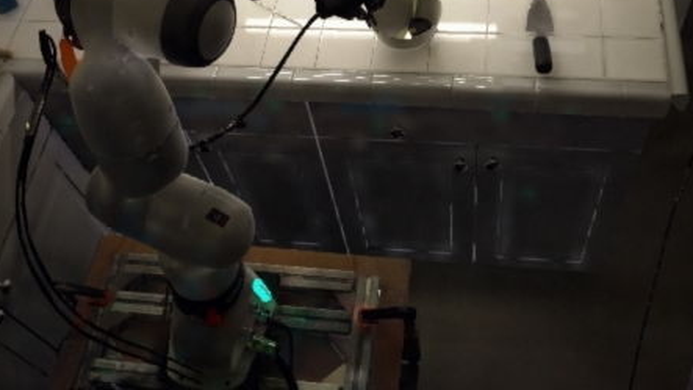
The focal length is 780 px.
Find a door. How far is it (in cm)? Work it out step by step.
Position in the image: (413, 191)
Opposite edges: (333, 196), (473, 203)
Apparent span = √((473 - 333)² + (203 - 196)²) = 140 px
Real span ≈ 33.9 cm
Depth = focal length × real span / apparent span = 780 × 33.9 / 140 = 188.9 cm
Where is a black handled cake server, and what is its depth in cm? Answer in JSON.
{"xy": [538, 11], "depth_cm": 154.8}
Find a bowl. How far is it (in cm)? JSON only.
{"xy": [430, 8], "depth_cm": 152.9}
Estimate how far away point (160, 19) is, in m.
0.832
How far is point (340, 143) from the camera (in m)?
1.695
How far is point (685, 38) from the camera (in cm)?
264.6
